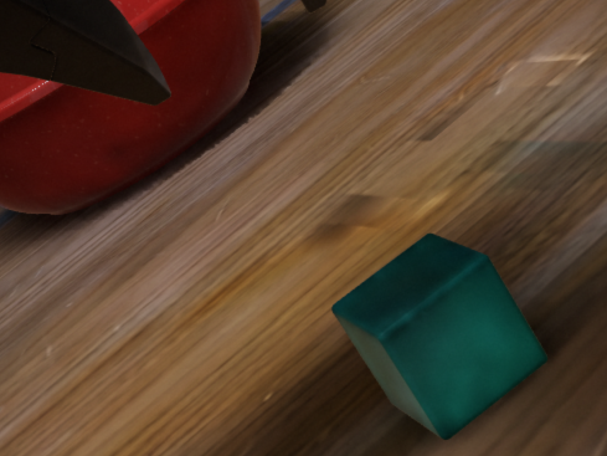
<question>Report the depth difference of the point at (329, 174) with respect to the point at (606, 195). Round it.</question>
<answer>0.11 metres</answer>
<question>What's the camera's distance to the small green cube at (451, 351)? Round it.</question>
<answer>0.26 metres</answer>
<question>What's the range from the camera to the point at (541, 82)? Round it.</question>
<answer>0.39 metres</answer>
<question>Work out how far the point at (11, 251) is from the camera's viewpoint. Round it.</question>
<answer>0.55 metres</answer>
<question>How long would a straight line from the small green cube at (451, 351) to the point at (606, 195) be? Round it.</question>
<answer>0.07 metres</answer>
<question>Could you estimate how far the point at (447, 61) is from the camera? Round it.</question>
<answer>0.46 metres</answer>
